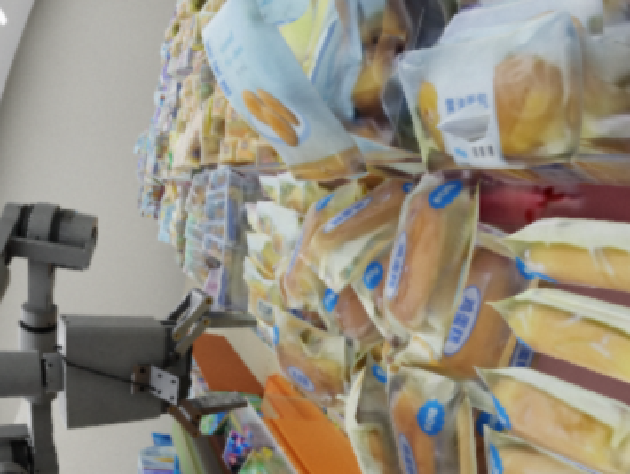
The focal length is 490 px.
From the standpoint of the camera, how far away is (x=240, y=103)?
0.39 metres

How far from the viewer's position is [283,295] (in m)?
0.62

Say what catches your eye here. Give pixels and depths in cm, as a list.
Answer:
- cake packet [320,361]: 49.1 cm

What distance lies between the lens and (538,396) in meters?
0.30

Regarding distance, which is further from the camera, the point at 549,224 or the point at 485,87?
the point at 549,224

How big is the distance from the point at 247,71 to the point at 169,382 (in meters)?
0.27

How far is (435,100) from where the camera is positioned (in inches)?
12.18

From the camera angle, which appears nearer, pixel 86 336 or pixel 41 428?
pixel 86 336

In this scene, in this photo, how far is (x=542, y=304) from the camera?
0.986 feet

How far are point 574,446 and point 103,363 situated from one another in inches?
14.58

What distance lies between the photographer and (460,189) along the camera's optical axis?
36.0 cm

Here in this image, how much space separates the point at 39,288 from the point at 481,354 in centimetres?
53.0

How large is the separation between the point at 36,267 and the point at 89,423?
26.3 centimetres

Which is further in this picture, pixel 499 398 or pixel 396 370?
pixel 396 370

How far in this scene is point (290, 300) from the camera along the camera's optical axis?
58.3cm

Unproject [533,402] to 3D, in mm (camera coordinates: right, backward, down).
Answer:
(149, -298, 113)

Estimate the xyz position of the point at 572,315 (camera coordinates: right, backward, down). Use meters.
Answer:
(0.166, -0.282, 0.049)

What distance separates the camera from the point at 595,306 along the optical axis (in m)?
0.28
